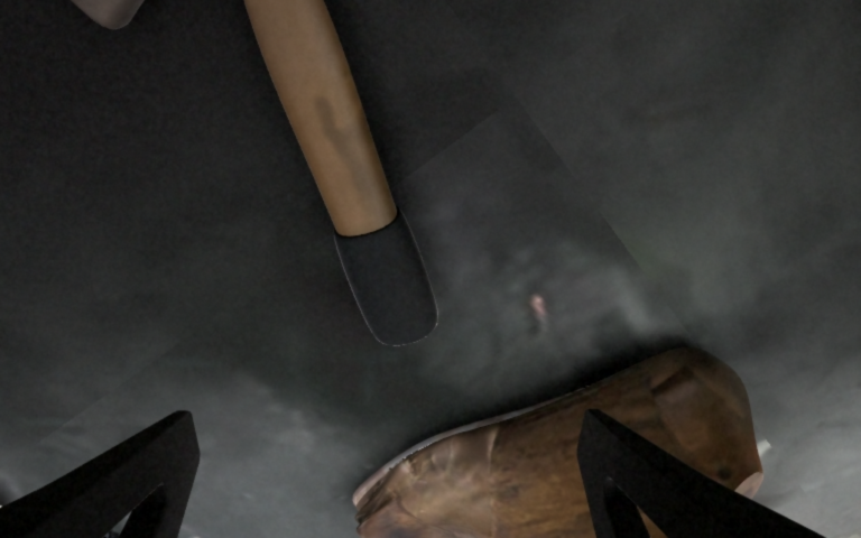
In the left-right direction, the hammer seen at (375, 220) is displaced from the claw by 0.9 centimeters to the left.
In the wrist camera view, aligning the jaws with pixel (774, 98) takes a move of 15.4 centimeters to the right and 5.8 centimeters up.
From the fingertips, the distance to pixel (283, 257) comes to 13.7 centimeters.
From the fingertips, the distance to pixel (630, 167) comes to 16.1 centimeters.
In camera coordinates, the hammer seen at (375, 220) has a depth of 19.4 centimeters.
Pixel (774, 98) lies ahead of the gripper tips, along the gripper axis, by 11.8 centimeters.
